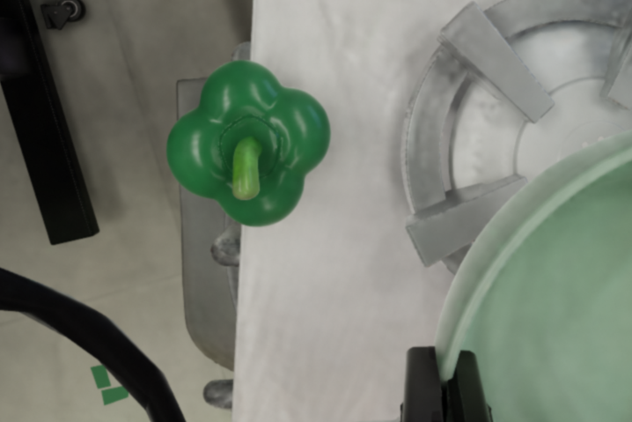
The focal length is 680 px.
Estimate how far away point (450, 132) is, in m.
0.265
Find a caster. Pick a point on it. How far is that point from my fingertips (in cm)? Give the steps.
Where the fingertips would meet: at (439, 397), depth ~ 14.5 cm
Caster: at (66, 9), depth ~ 107.1 cm
Ahead = object depth - fingertip depth = 107.1 - 14.5 = 92.6 cm
Right of the fingertips ~ -54.0 cm
Down from the fingertips ~ -25.6 cm
Total distance = sqrt(ahead**2 + right**2 + down**2) = sqrt(92.6**2 + (-54.0)**2 + (-25.6)**2) = 110.2 cm
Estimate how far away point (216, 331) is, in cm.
50.9
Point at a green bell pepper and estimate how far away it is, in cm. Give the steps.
Location: (264, 164)
Edges: (213, 199), (285, 86)
Size in the image = sqrt((285 - 213)**2 + (199 - 86)**2) = 134 px
Physical size ~ 4.0 cm
Distance from the camera = focal length * physical size / size in the image = 680 * 4.0 / 134 = 20.3 cm
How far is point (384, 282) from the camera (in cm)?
26.7
